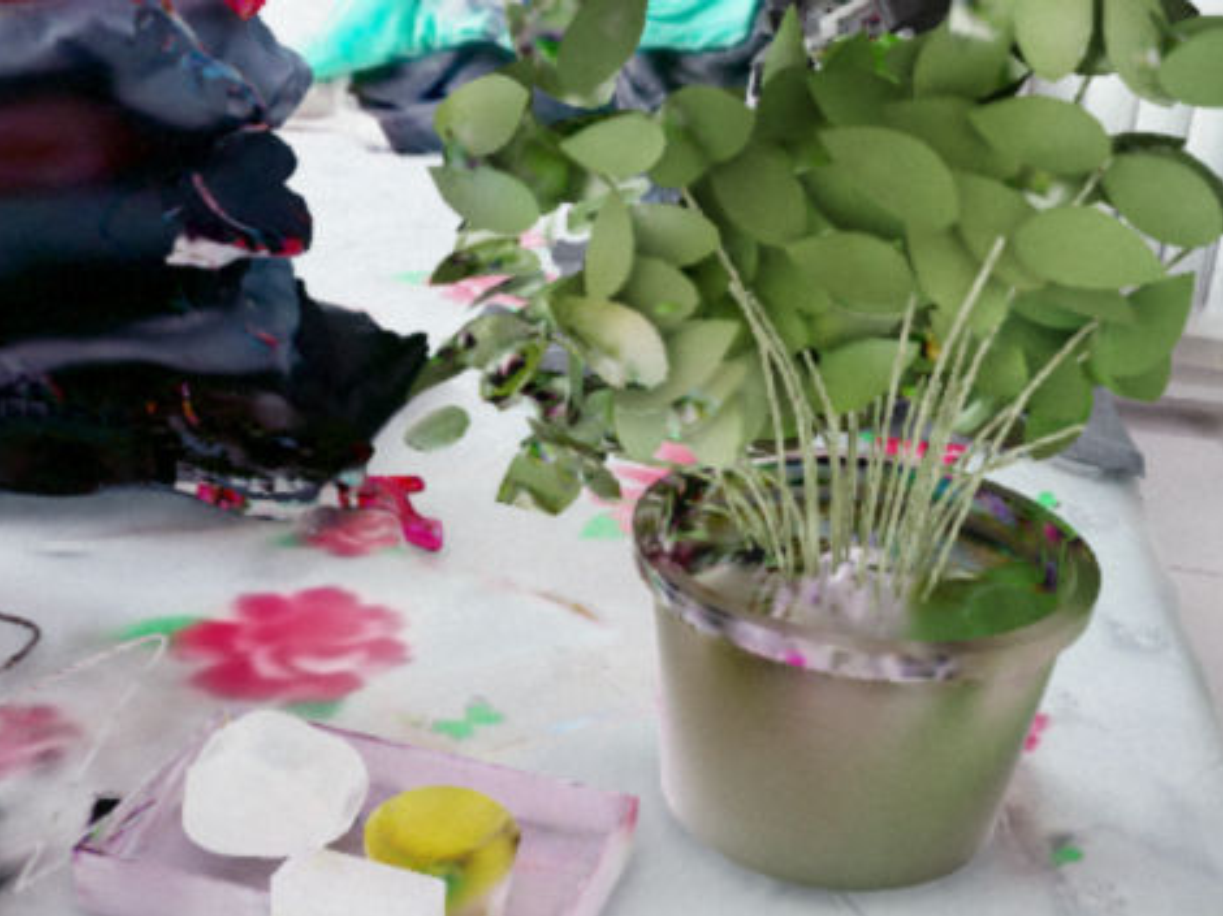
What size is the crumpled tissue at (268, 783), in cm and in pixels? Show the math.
Actual size ≈ 7.8 cm
Opposite edges: (185, 783), (368, 783)
Size in pixels = 368 − 185 = 183 px
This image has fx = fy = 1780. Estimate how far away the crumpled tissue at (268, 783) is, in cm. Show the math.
Depth = focal length × actual size / size in pixels = 1780 × 7.8 / 183 = 75.9 cm
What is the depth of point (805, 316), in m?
0.788
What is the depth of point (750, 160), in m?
0.683
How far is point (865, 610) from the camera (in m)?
0.787
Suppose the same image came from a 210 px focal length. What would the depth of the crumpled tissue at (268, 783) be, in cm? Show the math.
Depth = focal length × actual size / size in pixels = 210 × 7.8 / 183 = 9.0 cm
